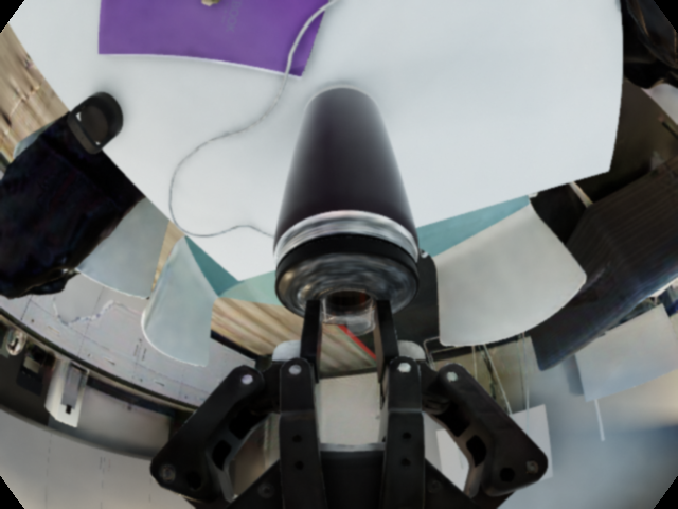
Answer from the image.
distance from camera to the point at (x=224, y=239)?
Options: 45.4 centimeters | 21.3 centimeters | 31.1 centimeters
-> 45.4 centimeters
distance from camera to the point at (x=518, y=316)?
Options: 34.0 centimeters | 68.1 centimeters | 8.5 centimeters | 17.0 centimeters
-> 68.1 centimeters
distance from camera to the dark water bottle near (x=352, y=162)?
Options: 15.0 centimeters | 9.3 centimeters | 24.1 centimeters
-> 15.0 centimeters
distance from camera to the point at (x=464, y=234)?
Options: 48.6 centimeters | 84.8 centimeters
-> 84.8 centimeters
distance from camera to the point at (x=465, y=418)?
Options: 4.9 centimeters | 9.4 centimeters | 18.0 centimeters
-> 9.4 centimeters
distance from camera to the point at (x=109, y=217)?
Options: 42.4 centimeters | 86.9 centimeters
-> 42.4 centimeters
